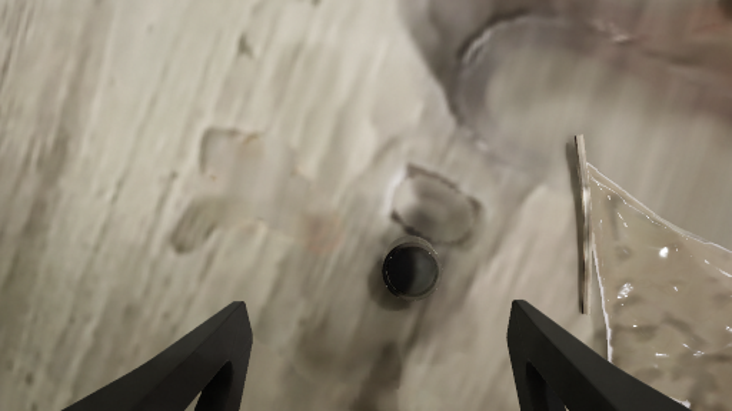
Let me know the depth of the thin stick located at 585,179. about 0.173 m
Find the depth of the small black cap located at 402,274. about 0.172 m
How far would I have to move to get from the small black cap located at 402,274 to the thin stick located at 585,179 in a straight line? about 0.085 m
Give me the direct distance from the spot at pixel 298,403 to the spot at pixel 265,156. about 0.115 m
What's the depth of the spot at pixel 285,62 in this frame? about 0.184 m
Estimate the camera's range to the spot at pixel 265,156. about 0.188 m
